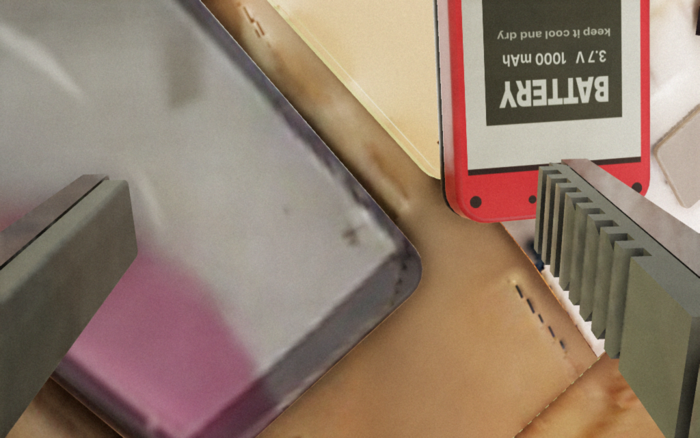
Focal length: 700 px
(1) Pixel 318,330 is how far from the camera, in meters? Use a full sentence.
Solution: From the viewpoint of this photo, pixel 318,330 is 0.159 meters away.
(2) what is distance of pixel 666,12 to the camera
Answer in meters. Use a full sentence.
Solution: In camera coordinates, pixel 666,12 has a depth of 0.166 meters.
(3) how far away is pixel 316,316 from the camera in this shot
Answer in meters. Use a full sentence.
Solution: The camera is separated from pixel 316,316 by 0.158 meters.
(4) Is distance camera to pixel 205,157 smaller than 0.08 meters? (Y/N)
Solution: N
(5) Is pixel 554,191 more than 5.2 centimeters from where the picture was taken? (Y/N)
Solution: Y
